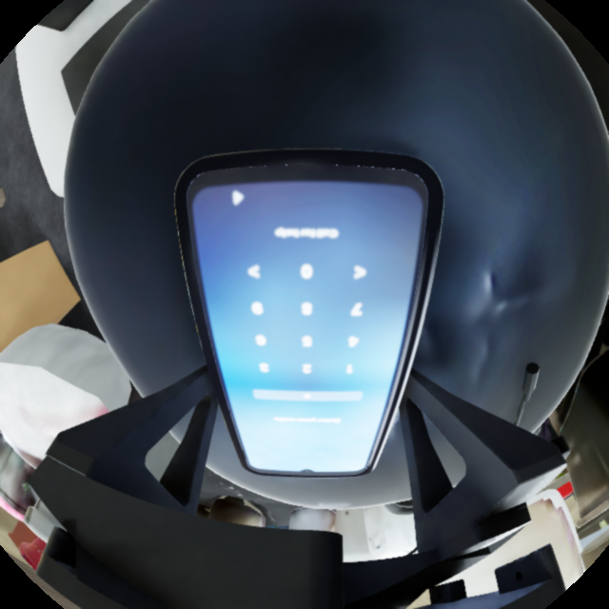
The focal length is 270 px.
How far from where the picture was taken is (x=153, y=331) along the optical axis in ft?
0.398

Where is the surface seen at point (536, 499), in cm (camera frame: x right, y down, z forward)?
(41.2, 34.6, 25.2)

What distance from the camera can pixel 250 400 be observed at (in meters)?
0.108

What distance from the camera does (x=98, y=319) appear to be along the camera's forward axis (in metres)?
0.123

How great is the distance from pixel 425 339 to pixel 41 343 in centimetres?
65.5

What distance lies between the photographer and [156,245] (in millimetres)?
101

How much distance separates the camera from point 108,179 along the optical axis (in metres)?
0.086

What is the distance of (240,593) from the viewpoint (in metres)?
0.022

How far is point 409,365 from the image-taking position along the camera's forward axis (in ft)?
0.312

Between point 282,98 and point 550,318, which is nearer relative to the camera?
point 282,98

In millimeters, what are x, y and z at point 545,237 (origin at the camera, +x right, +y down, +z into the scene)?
(115, -32, 88)

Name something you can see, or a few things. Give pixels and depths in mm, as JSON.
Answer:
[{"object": "black smartphone", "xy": [318, 296], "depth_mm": 83}]

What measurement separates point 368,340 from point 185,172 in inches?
3.15

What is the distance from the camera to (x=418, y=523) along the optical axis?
0.071 metres

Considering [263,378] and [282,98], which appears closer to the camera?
[282,98]

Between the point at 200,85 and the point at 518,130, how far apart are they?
0.418 feet

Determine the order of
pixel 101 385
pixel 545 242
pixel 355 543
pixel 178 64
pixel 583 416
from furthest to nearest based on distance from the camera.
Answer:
pixel 355 543
pixel 101 385
pixel 583 416
pixel 545 242
pixel 178 64

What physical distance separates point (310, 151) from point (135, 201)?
3.09 inches
